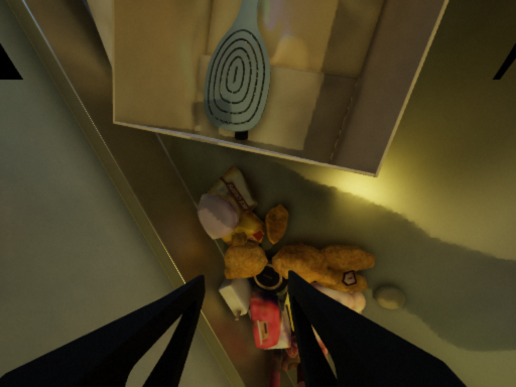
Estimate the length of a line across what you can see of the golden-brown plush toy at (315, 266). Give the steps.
Actual size ≈ 13.0 cm
Opposite edges: (272, 263), (359, 270)
Apparent size = √((359 - 272)² + (270 - 263)²) = 87 px
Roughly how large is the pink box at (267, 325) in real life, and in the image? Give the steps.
Actual size ≈ 9.2 cm
Opposite edges: (264, 291), (269, 347)
Apparent size = √((269 - 264)² + (347 - 291)²) = 56 px
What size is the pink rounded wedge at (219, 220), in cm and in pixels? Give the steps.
Actual size ≈ 7.2 cm
Opposite edges: (206, 193), (227, 235)
Apparent size = √((227 - 206)² + (235 - 193)²) = 47 px
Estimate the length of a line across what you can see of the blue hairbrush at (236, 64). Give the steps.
Actual size ≈ 7.8 cm
Opposite edges: (209, 61), (269, 68)
Apparent size = √((269 - 209)² + (68 - 61)²) = 60 px
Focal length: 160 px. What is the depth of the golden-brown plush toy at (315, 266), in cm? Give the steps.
Depth = focal length × actual size / apparent size = 160 × 13.0 / 87 = 23.9 cm
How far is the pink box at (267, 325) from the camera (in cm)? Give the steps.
Depth = focal length × actual size / apparent size = 160 × 9.2 / 56 = 26.3 cm
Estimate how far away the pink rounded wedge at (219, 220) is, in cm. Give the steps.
Depth = focal length × actual size / apparent size = 160 × 7.2 / 47 = 24.5 cm
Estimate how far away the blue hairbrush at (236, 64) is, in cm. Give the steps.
Depth = focal length × actual size / apparent size = 160 × 7.8 / 60 = 20.8 cm
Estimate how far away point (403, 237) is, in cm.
24.5
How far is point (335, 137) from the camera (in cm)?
20.6
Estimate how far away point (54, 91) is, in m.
0.206
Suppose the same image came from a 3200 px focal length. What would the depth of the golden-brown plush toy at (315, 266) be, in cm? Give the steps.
Depth = focal length × actual size / apparent size = 3200 × 13.0 / 87 = 478.2 cm
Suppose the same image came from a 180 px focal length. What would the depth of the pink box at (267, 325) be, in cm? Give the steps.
Depth = focal length × actual size / apparent size = 180 × 9.2 / 56 = 29.6 cm
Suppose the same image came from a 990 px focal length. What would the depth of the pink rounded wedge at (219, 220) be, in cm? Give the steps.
Depth = focal length × actual size / apparent size = 990 × 7.2 / 47 = 151.7 cm
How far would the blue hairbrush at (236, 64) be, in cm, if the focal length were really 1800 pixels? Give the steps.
Depth = focal length × actual size / apparent size = 1800 × 7.8 / 60 = 234.0 cm
